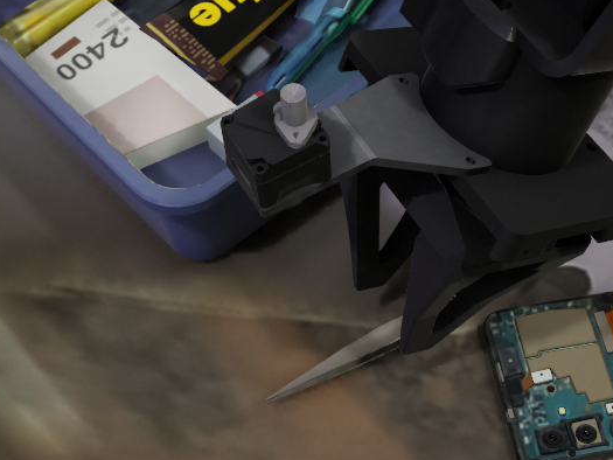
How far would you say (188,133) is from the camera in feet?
1.951

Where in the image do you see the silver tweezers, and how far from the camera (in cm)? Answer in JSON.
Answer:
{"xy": [384, 339], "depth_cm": 53.2}

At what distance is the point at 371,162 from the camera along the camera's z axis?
41.5 centimetres

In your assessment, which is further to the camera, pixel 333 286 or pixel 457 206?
pixel 333 286

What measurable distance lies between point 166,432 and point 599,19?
0.241 m

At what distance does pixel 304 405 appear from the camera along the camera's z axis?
52.7cm

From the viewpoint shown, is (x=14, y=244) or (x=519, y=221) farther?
(x=14, y=244)

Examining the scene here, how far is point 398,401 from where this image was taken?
525 millimetres

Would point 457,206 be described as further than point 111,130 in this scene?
No

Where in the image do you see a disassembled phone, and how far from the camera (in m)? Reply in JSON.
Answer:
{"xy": [559, 374], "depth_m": 0.519}

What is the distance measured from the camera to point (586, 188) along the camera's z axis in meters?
0.444

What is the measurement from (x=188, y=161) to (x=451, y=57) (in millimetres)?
205

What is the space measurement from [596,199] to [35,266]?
250 millimetres

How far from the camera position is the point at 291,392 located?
1.722ft

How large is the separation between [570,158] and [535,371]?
107mm

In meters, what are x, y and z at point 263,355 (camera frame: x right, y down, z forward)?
(-0.017, 0.051, 0.541)

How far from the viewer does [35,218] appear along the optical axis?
1.931 ft

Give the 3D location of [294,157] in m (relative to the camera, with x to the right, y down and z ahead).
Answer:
(-0.003, -0.021, 0.392)

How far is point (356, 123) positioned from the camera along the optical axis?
0.424 meters
